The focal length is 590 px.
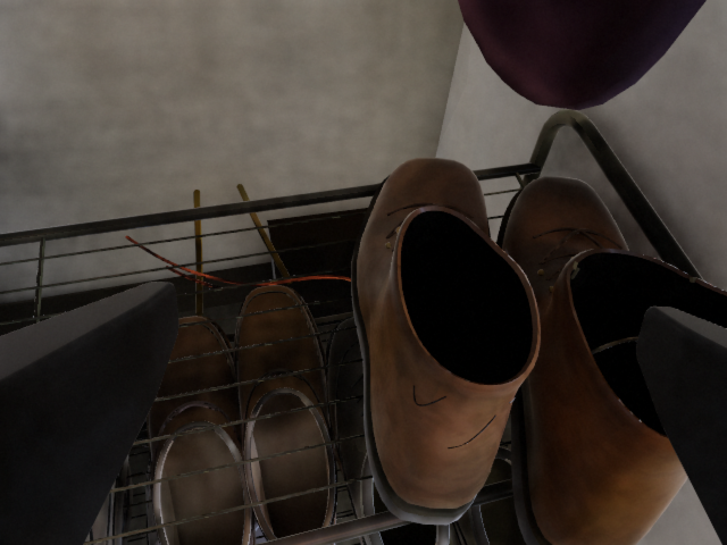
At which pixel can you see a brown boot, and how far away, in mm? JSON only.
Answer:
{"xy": [429, 223], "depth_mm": 312}

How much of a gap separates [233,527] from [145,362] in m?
0.49

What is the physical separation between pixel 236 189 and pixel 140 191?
5.19 inches

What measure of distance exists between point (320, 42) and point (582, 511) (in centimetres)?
59.2

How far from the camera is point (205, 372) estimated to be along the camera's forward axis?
0.58m

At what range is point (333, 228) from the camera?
0.92 metres

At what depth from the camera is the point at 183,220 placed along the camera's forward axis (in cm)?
50.9

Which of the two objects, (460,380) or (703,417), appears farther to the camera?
(460,380)

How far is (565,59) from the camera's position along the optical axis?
8.8 centimetres

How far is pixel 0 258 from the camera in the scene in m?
0.86

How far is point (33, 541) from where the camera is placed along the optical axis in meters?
0.07

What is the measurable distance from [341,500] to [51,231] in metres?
0.59

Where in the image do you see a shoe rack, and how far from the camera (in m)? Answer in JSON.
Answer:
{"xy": [127, 224], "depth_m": 0.498}

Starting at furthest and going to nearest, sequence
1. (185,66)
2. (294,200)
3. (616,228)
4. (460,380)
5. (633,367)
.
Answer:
(185,66) > (294,200) > (616,228) > (633,367) > (460,380)

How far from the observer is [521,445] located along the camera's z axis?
1.241ft

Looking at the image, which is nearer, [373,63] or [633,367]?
[633,367]

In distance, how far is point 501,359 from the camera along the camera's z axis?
33.4cm

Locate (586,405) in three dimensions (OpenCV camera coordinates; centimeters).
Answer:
(9.6, 5.7, 25.5)

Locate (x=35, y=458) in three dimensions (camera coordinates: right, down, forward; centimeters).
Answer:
(-3.9, 2.2, 7.2)
